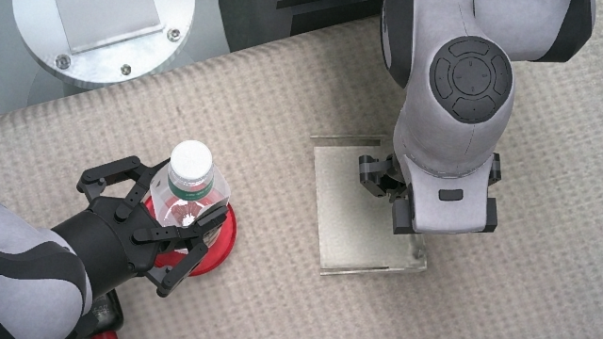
The white cap at (197, 158) lies at roughly 193 centimetres from the camera.
The true width of the white cap at (197, 158) is 4 centimetres.
